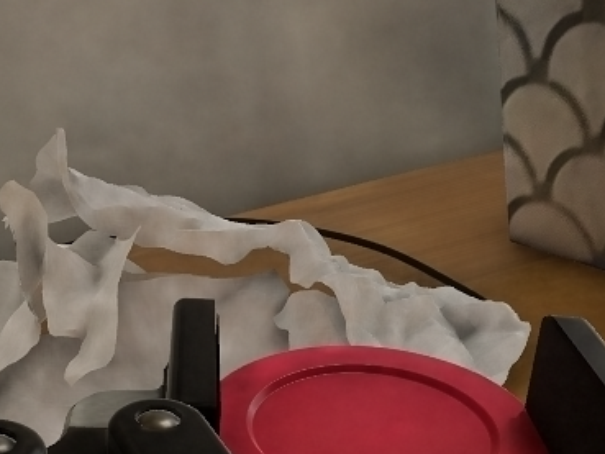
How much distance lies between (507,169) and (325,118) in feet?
0.540

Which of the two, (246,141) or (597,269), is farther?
(246,141)

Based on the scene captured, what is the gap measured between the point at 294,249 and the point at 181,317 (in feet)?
0.588

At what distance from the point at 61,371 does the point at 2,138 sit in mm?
229

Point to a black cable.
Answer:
(338, 236)

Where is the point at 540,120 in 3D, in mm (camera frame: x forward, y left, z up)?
(415, -94, 42)

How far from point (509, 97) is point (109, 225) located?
184mm

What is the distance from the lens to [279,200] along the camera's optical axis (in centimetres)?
58.8

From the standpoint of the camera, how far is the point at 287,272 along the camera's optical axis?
1.488ft

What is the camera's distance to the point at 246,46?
555mm

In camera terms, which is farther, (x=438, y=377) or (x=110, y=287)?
(x=110, y=287)

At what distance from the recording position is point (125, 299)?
1.130 feet

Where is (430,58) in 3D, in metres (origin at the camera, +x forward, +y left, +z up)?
(0.589, -0.072, 0.095)

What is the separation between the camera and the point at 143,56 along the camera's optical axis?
1.772 feet

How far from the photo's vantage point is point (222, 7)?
0.545m

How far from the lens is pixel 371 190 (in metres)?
0.540

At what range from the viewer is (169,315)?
345 millimetres
